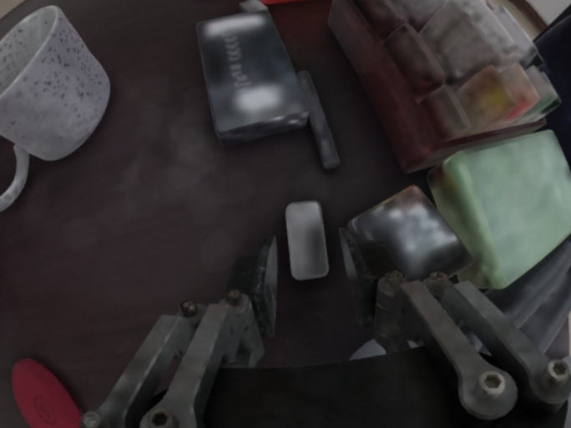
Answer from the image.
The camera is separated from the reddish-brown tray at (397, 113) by 5.9 in.
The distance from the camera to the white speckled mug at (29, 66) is 3.3 in.
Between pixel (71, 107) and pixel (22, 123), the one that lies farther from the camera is pixel (71, 107).
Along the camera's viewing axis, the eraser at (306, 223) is 5.7 in out.
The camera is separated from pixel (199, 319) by 2.7 in.
